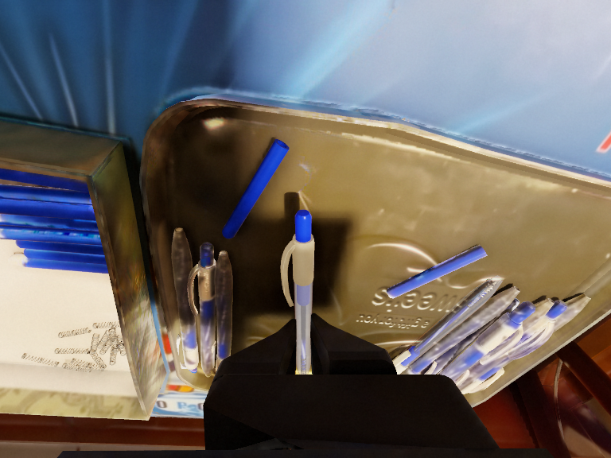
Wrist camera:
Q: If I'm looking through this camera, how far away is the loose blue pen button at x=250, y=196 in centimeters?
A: 12.3
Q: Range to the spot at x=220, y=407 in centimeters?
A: 7.0
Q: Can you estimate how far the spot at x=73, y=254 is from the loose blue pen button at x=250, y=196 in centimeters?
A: 10.3
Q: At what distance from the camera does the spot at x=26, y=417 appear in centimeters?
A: 55.3
